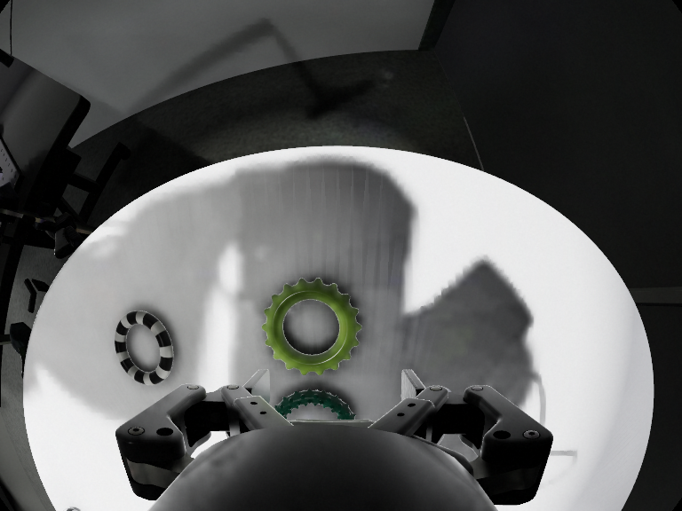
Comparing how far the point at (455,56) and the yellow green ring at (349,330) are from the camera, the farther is the point at (455,56).
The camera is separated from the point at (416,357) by 189 millimeters.
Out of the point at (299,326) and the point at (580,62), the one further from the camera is the point at (580,62).
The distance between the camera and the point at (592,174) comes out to 634 millimeters.
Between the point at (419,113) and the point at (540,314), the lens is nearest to the point at (540,314).
